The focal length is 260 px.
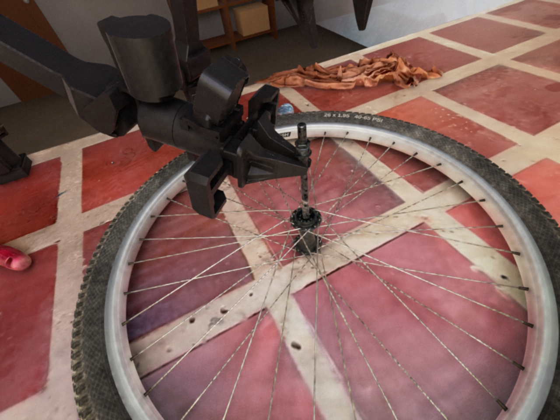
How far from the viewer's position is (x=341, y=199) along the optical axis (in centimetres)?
47.5

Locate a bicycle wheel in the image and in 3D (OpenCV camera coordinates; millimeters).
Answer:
[539,395], at (223, 160, 228)

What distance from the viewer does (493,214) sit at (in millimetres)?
376

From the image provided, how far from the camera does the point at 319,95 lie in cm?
71.9

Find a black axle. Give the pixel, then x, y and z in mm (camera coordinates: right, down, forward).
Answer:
[302,152], at (24, -60, 276)

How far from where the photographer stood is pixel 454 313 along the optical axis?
0.333 meters

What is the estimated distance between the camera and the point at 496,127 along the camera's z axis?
1.825 feet

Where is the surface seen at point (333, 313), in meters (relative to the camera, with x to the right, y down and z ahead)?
(0.066, 0.127, 0.326)

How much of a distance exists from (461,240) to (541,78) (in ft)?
1.959

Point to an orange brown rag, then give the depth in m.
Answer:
(353, 78), 0.705 m

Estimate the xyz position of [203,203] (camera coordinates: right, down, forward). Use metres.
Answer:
(-0.074, -0.007, 0.256)

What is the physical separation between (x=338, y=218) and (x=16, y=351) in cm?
50.2

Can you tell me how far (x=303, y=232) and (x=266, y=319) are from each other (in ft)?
0.417

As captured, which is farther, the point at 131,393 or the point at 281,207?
the point at 281,207

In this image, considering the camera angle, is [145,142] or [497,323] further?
[145,142]

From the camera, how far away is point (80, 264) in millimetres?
444

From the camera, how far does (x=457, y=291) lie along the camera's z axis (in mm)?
350

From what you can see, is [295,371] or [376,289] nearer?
[295,371]

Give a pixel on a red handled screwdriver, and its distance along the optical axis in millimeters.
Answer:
(10,258), 431 millimeters

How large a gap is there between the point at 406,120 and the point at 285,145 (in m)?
0.439

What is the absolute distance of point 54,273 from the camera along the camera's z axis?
0.438m
